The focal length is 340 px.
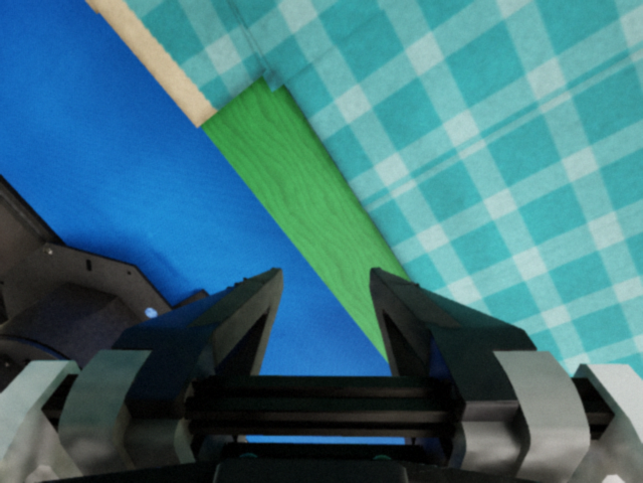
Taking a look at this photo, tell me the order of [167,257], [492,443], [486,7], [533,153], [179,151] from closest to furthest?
[492,443] < [486,7] < [533,153] < [179,151] < [167,257]

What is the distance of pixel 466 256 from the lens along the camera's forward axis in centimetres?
20.2

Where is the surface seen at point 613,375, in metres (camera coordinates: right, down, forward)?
(0.069, 0.032, 0.081)

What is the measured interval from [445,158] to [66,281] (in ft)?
1.182

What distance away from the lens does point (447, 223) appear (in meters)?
0.196

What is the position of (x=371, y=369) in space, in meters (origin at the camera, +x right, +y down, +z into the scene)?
(0.054, 0.139, 0.370)

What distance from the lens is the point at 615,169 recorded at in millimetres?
172

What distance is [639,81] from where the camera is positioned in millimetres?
155

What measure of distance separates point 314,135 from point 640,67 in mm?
152

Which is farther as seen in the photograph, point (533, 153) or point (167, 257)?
point (167, 257)

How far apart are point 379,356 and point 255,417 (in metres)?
0.303

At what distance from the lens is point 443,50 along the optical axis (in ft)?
0.526

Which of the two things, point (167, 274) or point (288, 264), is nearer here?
point (288, 264)

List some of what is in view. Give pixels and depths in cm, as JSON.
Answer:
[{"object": "board", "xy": [326, 216], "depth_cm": 20.9}]

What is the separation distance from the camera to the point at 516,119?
0.556 feet

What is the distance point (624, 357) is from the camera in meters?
0.218

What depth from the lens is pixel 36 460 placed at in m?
0.078

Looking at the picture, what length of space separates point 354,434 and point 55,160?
0.361 metres
